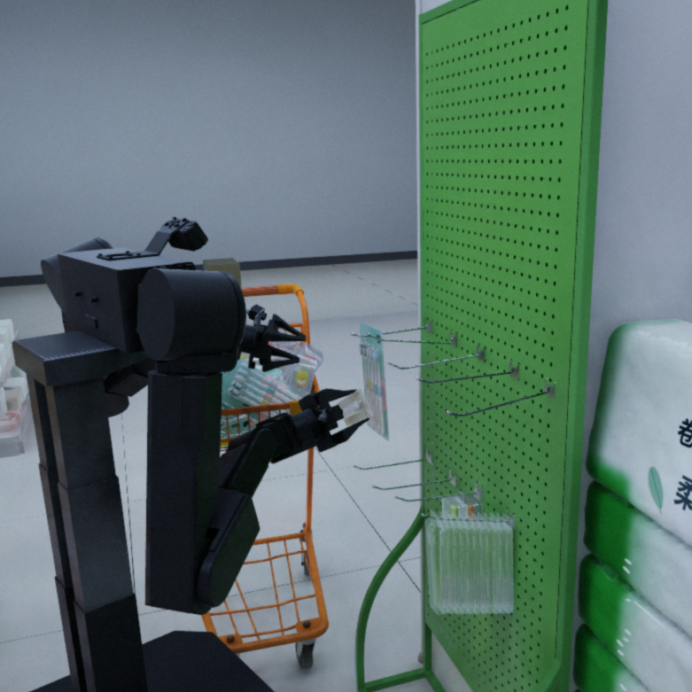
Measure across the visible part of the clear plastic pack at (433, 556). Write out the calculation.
Real size ~ 18.7 cm
Opposite edges: (431, 509), (437, 614)
Size in the image = sqrt((437 - 431)**2 + (614 - 509)**2) = 105 px
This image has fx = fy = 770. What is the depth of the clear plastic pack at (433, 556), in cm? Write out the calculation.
Depth = focal length * real size / size in the image = 770 * 18.7 / 105 = 137.1 cm
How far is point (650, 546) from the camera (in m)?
1.079
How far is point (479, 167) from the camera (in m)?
1.327
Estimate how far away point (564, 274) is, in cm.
110.9
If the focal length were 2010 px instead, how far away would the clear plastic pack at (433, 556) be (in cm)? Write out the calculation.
Depth = focal length * real size / size in the image = 2010 * 18.7 / 105 = 358.0 cm
